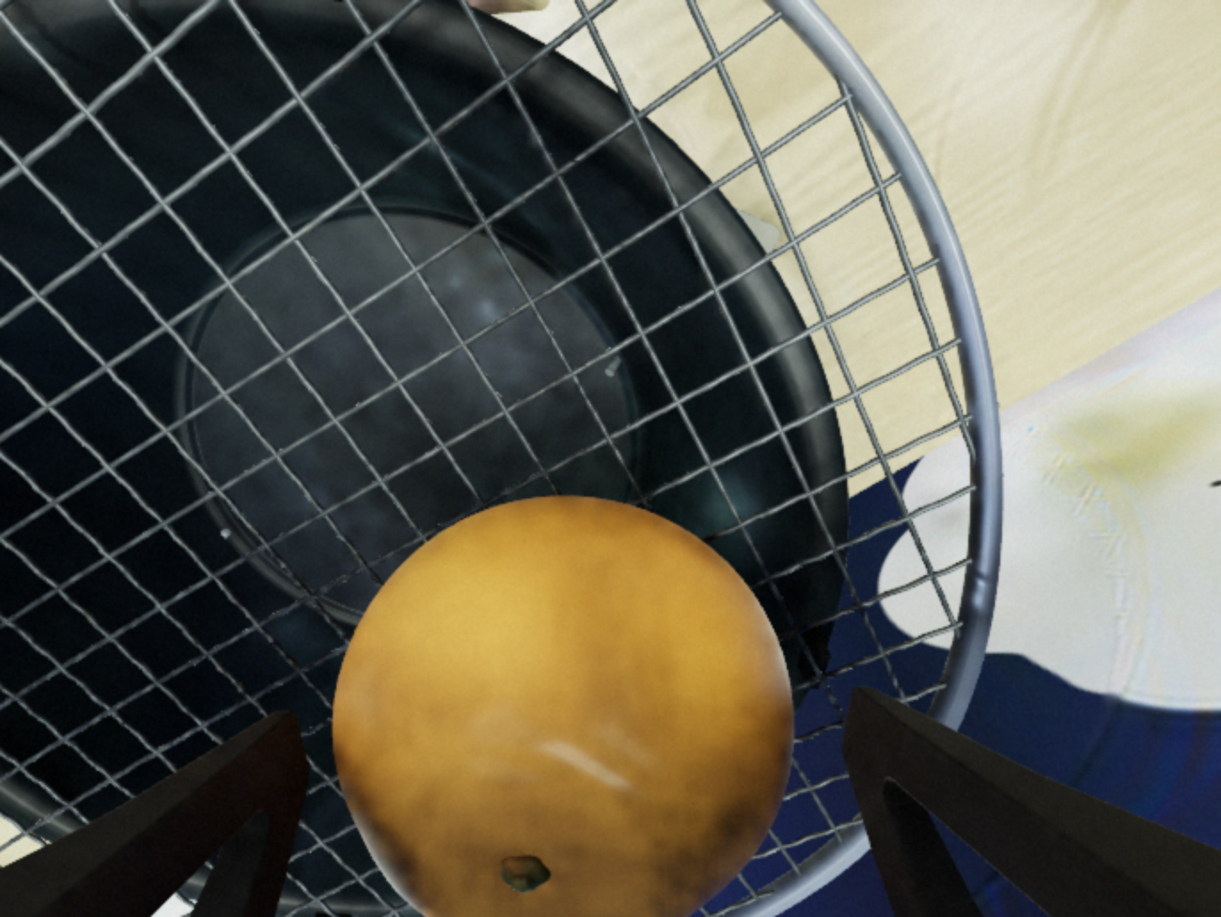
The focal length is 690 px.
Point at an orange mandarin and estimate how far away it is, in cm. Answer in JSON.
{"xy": [479, 727], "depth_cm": 8.5}
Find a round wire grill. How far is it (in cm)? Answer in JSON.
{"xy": [976, 383], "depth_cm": 11.6}
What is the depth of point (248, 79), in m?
0.129
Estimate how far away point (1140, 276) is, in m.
0.293
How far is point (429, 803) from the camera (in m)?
0.088
